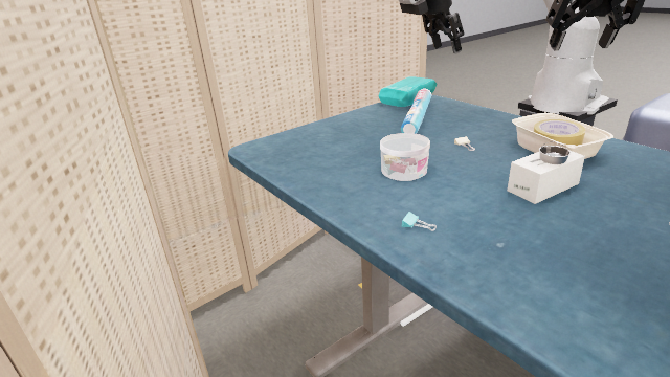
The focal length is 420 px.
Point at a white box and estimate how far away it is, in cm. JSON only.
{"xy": [543, 177], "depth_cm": 73.1}
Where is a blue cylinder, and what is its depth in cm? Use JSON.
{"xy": [415, 120], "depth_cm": 104.9}
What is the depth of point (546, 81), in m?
1.122
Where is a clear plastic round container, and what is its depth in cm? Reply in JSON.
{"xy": [396, 170], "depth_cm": 84.9}
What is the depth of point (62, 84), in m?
0.523
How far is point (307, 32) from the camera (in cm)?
156.5
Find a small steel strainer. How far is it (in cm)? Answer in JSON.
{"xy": [546, 154], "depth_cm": 78.0}
